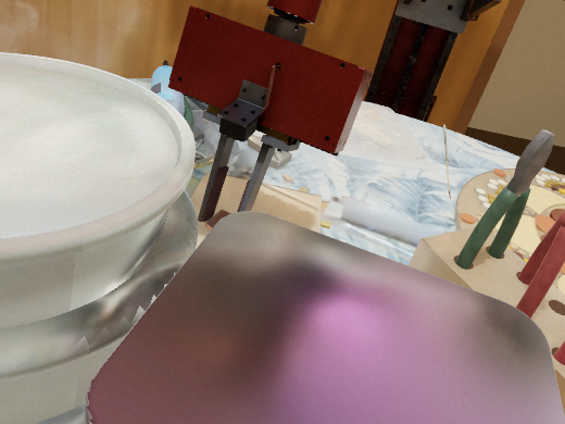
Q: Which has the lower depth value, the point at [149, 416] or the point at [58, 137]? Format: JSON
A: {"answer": "point at [149, 416]"}
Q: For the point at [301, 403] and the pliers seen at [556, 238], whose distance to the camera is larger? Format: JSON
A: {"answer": "pliers seen at [556, 238]"}
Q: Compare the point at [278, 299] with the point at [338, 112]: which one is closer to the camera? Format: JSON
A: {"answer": "point at [278, 299]"}
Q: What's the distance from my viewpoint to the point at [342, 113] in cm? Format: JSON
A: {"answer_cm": 42.3}
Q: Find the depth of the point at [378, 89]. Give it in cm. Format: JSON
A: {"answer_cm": 116.6}
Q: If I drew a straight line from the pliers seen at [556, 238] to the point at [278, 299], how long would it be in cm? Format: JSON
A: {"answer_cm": 21.6}
